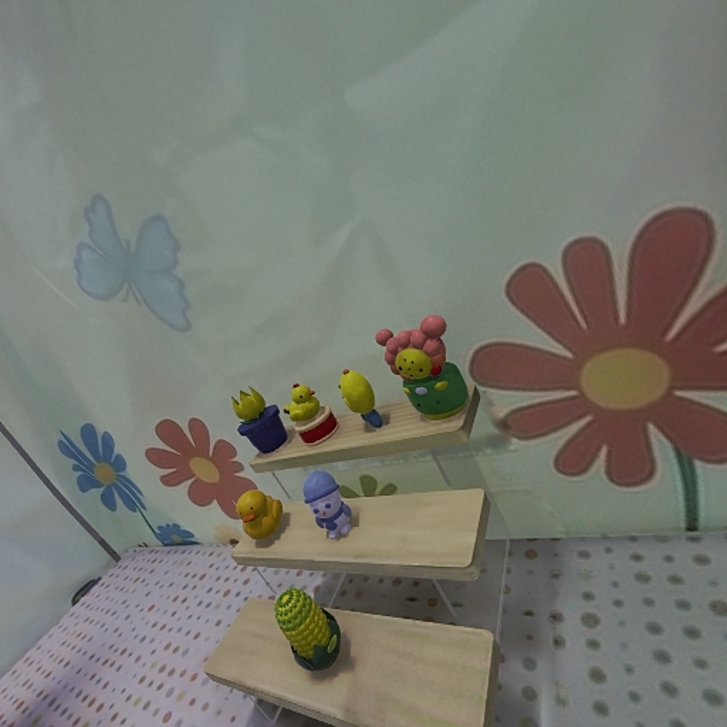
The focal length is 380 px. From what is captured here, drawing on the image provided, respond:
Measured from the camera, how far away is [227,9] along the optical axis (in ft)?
0.691

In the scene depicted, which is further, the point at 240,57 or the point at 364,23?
the point at 240,57

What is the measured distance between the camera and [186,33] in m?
0.224

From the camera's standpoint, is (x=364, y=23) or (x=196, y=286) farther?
(x=196, y=286)

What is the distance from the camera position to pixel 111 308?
1.146ft

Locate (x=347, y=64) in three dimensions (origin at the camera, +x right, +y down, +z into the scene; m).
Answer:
(-0.009, -0.161, 0.203)

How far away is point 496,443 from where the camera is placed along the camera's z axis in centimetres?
28.3

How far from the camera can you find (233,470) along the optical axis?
42.8cm

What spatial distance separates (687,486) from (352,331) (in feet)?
0.786

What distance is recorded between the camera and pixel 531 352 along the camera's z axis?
0.240 m

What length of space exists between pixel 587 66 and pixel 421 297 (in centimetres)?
13.6

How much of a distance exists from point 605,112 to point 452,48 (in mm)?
79

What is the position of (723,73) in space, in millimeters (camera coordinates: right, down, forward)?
(145, -117, 152)

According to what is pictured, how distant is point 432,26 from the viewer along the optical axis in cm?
18.3

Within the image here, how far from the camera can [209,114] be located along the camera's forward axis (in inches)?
9.54

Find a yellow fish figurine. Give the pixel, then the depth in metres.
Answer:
(352, 395), 0.263 metres

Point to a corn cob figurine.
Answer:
(323, 646)

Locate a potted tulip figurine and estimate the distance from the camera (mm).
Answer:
(269, 439), 324 mm

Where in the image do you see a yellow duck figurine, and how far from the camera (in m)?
(267, 510), 0.288 m

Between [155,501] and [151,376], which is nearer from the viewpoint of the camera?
[151,376]

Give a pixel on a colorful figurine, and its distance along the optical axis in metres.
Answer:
(408, 357), 0.227 metres

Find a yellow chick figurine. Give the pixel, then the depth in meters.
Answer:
(320, 428), 0.293 meters

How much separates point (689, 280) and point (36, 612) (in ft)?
2.704
